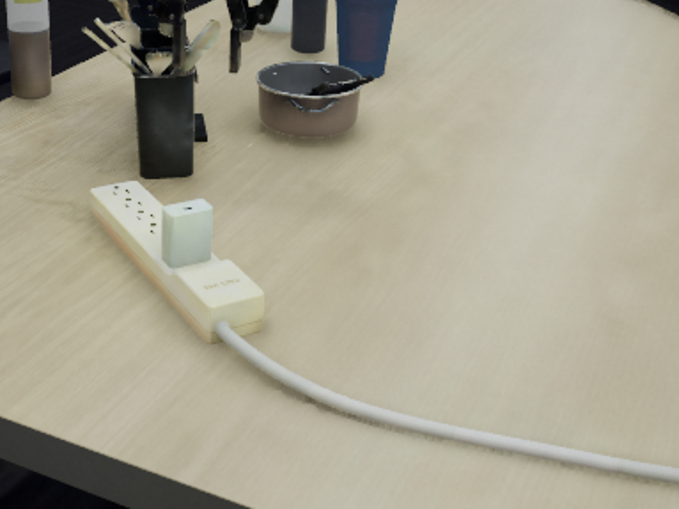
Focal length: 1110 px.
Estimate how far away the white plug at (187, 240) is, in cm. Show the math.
Physical size ~ 5.2 cm
Opposite edges: (187, 202), (187, 266)
Size in pixels = 266 - 202 = 64 px
Distance from the camera = focal length * physical size / size in pixels = 1110 * 5.2 / 64 = 90.2 cm
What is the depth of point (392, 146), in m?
1.216
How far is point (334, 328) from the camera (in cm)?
86.7
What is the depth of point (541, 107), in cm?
133.7
